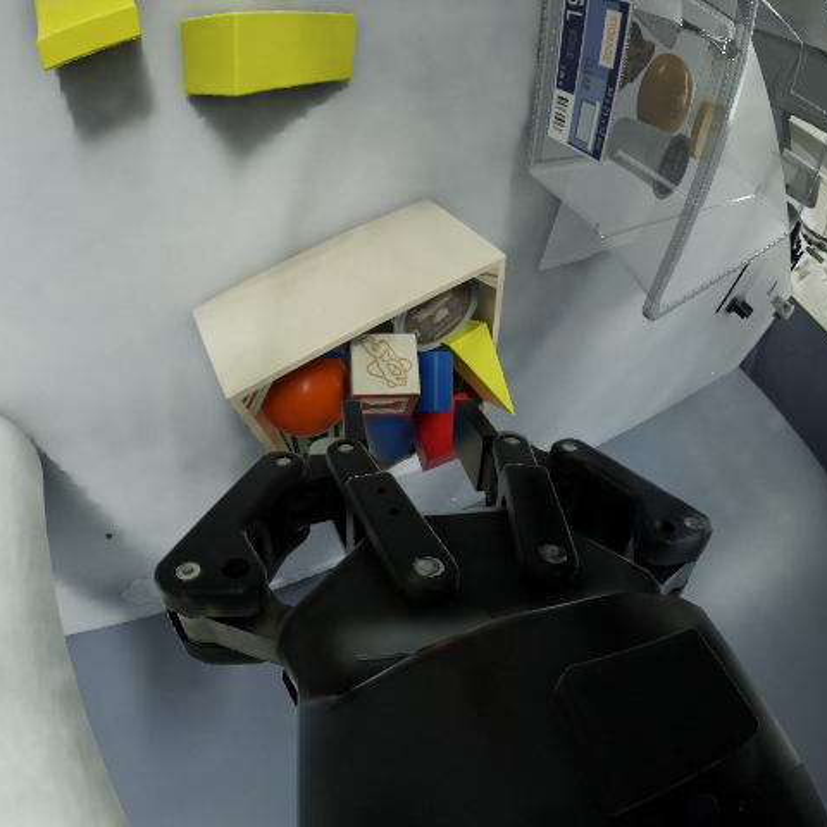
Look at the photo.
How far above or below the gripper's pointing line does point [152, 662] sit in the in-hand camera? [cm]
33.0 down
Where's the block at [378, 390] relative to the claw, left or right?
left
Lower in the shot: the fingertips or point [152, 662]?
Point [152, 662].
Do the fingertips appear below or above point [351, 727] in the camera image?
Above.
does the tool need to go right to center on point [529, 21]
Yes.
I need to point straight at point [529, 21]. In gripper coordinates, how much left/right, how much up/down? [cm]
6.8 right, 19.6 up
